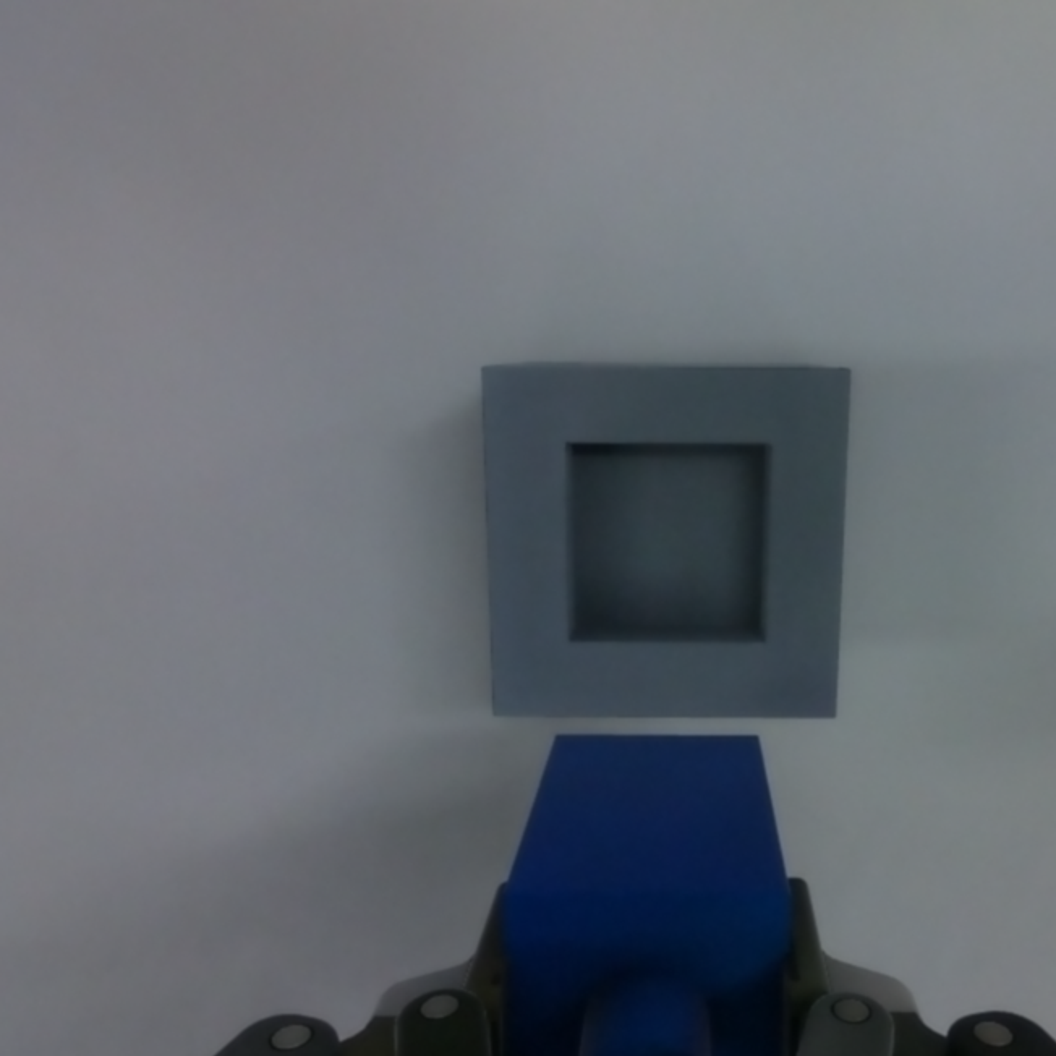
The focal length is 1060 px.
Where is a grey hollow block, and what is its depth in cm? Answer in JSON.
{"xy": [689, 587], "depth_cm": 28.8}
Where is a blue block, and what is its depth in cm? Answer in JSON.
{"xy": [674, 877], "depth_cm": 16.8}
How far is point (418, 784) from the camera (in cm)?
36.9
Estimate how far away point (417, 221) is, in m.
0.327
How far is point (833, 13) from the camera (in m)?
0.314
